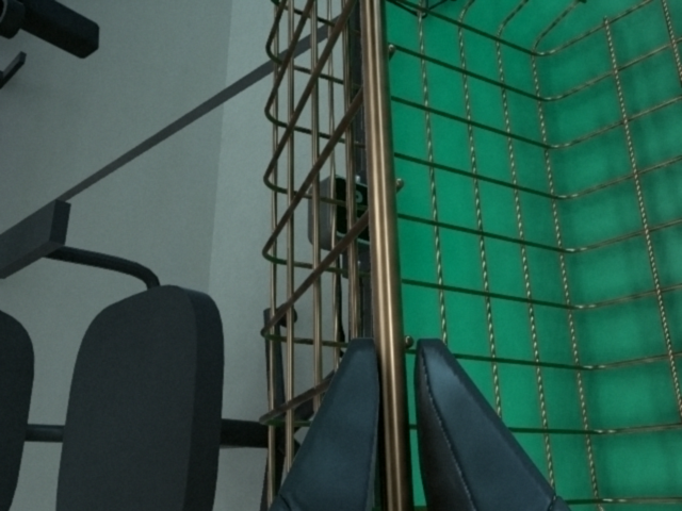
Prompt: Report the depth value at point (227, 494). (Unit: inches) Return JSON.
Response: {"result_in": 65.4}

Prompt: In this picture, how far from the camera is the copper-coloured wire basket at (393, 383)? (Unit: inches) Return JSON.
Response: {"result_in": 3.9}

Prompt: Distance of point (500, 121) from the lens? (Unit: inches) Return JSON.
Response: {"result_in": 14.9}

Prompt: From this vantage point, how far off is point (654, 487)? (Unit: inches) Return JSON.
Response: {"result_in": 10.8}

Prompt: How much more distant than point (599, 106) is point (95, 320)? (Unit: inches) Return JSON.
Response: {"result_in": 39.2}

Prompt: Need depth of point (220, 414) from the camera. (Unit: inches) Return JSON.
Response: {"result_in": 41.0}

